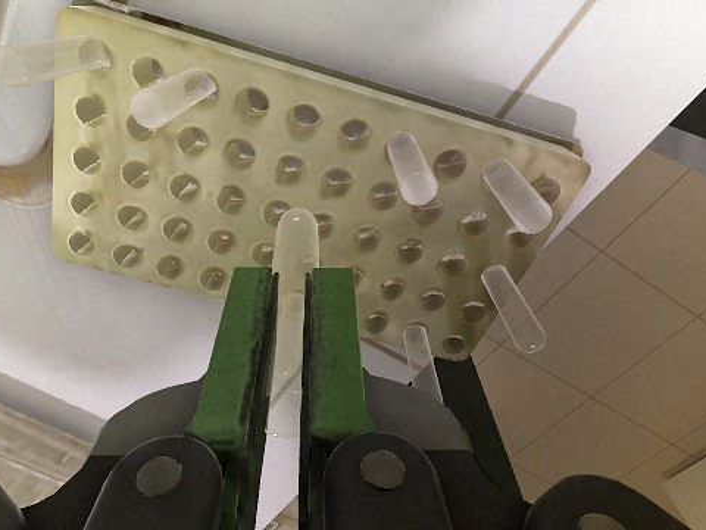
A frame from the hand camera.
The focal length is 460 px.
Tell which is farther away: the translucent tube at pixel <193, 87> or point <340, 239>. Point <340, 239>.
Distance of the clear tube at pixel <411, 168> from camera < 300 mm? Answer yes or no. Yes.
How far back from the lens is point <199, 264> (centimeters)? About 21.4 cm.
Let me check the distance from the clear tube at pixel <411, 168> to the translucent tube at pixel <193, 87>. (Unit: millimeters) About 80 mm.
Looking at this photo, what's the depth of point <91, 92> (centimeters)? About 17.5 cm.
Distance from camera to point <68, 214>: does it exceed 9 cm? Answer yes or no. Yes.
